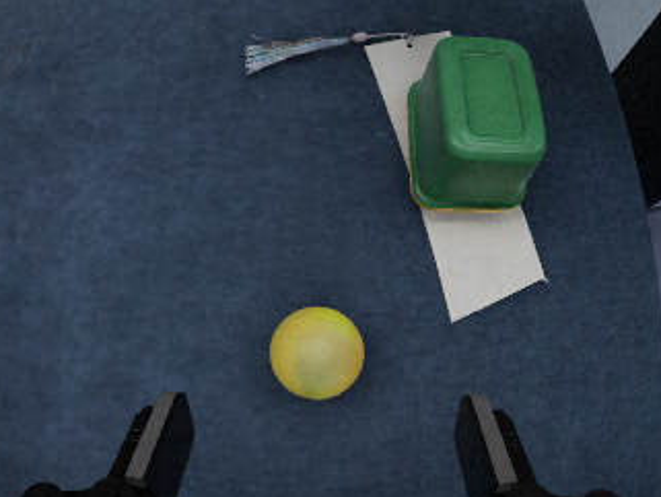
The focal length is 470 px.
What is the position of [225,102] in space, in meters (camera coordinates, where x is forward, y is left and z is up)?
(0.312, 0.074, 0.102)

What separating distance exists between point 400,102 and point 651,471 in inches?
12.32

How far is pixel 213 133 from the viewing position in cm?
30.7

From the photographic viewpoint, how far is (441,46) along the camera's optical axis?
0.759 feet

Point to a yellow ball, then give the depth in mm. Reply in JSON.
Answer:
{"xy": [314, 335], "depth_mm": 226}

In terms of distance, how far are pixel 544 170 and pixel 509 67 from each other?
9.3 centimetres

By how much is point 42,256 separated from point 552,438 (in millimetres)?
361

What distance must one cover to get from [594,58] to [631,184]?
0.361 ft

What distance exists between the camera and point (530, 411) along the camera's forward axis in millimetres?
258

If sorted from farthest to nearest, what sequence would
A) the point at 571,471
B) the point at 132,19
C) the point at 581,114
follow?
the point at 132,19
the point at 581,114
the point at 571,471

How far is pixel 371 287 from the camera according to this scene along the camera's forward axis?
0.917ft

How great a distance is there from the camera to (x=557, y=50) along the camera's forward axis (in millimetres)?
316

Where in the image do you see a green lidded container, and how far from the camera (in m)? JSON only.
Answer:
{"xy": [484, 116], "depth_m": 0.221}

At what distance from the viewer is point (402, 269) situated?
11.08 inches

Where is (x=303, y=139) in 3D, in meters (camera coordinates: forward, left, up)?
(0.303, 0.018, 0.072)

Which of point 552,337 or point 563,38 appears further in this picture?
point 563,38

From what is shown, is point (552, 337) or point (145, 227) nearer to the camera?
point (552, 337)

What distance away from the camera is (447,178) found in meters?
0.240

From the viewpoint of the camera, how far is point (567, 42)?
318 mm
